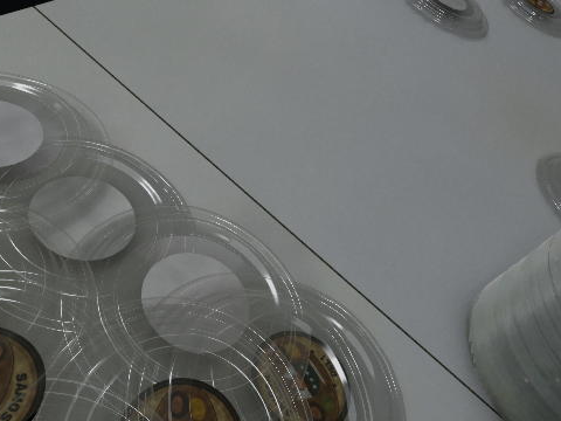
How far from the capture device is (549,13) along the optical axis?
94.6cm

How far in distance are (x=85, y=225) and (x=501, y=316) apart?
28.7cm

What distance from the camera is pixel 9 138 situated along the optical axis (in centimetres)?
33.9

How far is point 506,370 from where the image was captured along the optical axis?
0.39 m

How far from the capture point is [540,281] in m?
0.38

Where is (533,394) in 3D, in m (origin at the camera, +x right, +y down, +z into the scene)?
(0.163, 0.119, 0.373)

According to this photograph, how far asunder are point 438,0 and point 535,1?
268 mm

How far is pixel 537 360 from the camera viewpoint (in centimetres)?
36.8

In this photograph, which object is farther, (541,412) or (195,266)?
(541,412)

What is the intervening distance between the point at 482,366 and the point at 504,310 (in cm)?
4.3

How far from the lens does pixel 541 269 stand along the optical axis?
0.38 meters

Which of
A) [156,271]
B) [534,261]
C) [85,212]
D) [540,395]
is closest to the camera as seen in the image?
[156,271]

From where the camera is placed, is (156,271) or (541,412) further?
(541,412)

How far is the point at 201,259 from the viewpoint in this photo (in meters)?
0.34

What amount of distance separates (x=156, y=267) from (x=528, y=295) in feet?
0.80

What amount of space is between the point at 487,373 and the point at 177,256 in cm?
23.4

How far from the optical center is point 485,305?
42.3 cm

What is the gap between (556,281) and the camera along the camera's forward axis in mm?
364

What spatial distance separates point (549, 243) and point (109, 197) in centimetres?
29.9

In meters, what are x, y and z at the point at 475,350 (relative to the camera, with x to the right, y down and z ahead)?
(0.140, 0.101, 0.415)

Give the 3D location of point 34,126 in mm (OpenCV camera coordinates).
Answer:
(-159, -54, 352)

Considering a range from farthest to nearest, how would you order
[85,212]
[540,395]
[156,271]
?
1. [540,395]
2. [85,212]
3. [156,271]

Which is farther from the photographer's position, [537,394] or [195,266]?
[537,394]
